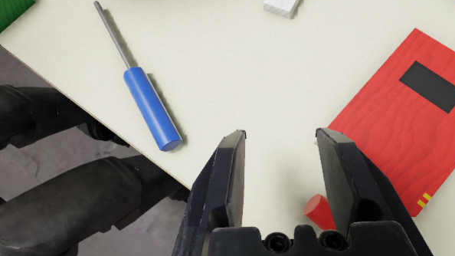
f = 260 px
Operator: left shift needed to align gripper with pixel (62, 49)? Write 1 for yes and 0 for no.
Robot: 1
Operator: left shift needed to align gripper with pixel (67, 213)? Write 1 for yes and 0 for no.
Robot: 1
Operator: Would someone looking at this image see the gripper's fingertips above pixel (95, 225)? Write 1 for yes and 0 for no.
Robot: 1.
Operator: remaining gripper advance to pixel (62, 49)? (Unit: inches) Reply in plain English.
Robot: 4.3 in more.
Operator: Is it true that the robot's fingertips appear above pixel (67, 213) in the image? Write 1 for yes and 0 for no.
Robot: 1.
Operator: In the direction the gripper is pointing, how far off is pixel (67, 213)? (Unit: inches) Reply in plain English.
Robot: Pixel (67, 213): 3.6 in.
